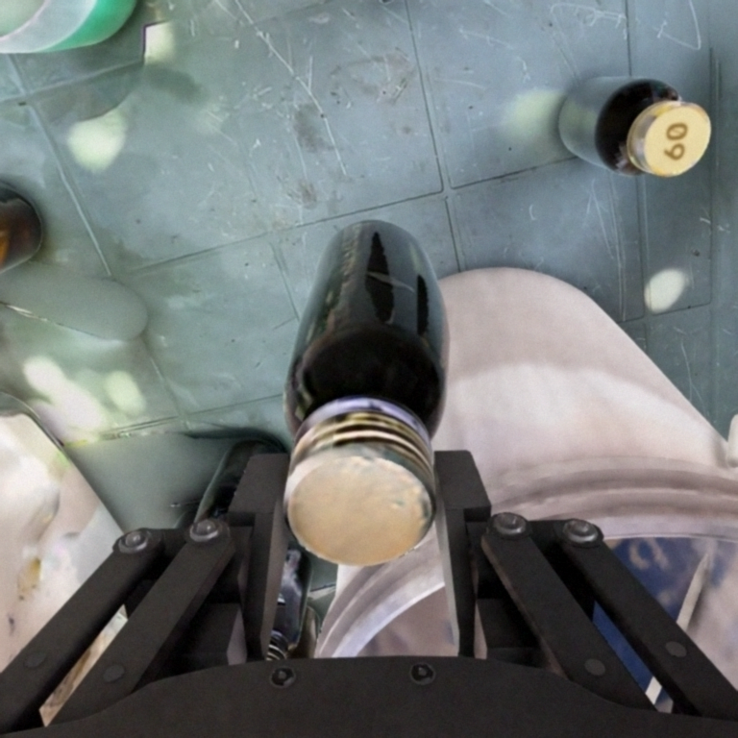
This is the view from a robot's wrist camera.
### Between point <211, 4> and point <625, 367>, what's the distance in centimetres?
28.0 centimetres

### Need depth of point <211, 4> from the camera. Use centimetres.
31.7 centimetres

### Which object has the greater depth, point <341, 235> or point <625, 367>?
point <625, 367>

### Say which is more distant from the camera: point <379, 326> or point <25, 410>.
point <25, 410>

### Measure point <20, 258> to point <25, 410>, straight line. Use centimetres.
11.7 centimetres

